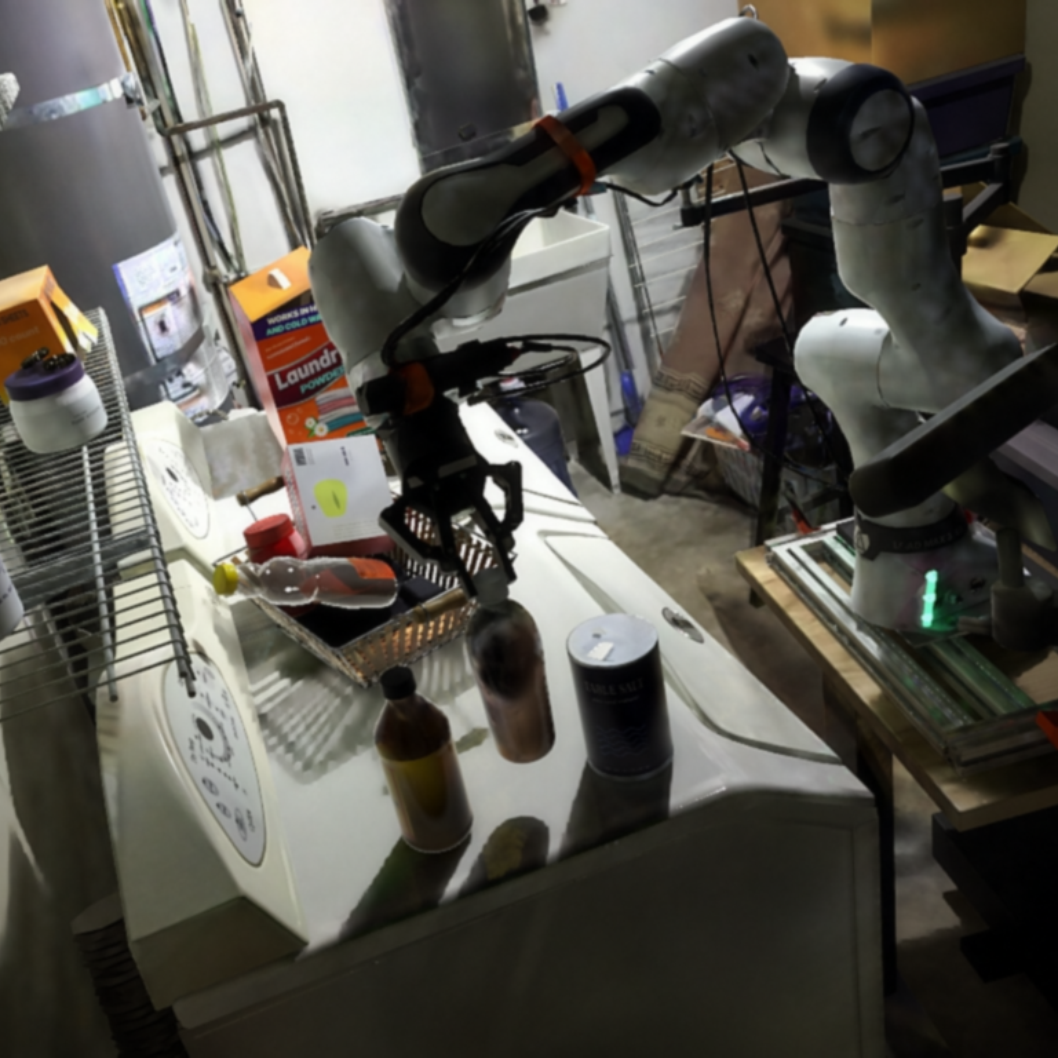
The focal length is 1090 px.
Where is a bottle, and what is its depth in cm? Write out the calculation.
Location: (413, 748)
Edges: (386, 783), (459, 761)
Apparent size = √((459 − 386)² + (783 − 761)²) = 76 px
True size ≈ 6.8 cm
Distance from the camera = focal length × true size / apparent size = 1090 × 6.8 / 76 = 97.5 cm
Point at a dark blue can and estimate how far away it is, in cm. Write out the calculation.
Location: (624, 729)
Edges: (608, 614), (632, 781)
Apparent size = √((632 − 608)² + (781 − 614)²) = 169 px
True size ≈ 15.9 cm
Distance from the camera = focal length × true size / apparent size = 1090 × 15.9 / 169 = 102.6 cm
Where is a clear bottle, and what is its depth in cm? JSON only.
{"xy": [320, 584], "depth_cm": 130.6}
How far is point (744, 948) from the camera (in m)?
1.09
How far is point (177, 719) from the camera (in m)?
1.05
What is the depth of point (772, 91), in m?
0.99
